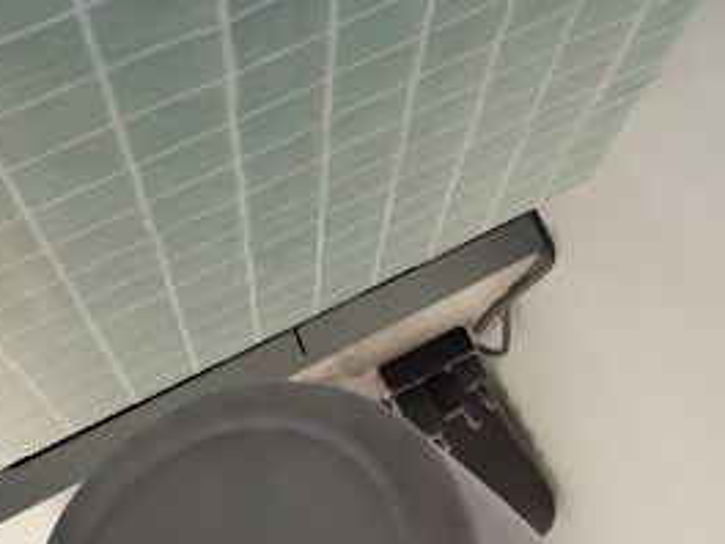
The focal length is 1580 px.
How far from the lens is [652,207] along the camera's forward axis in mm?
943

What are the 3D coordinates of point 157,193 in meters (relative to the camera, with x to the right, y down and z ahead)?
(-0.077, -0.030, 0.623)

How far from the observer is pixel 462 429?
1.50 m

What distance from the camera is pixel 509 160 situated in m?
0.86

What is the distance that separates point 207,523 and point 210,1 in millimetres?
300

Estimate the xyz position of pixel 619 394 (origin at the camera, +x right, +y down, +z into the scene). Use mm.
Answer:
(193, 92, 1180)

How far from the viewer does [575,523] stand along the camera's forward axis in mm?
1505

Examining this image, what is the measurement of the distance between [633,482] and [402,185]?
54.3cm

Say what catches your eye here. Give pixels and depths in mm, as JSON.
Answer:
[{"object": "socket strip", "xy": [413, 375], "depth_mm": 1294}]

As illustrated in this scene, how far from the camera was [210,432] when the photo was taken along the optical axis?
7.96 inches

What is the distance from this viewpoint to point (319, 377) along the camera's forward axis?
3.961 ft

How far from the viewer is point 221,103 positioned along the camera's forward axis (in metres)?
0.56

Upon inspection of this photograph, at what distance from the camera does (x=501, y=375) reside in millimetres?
1510
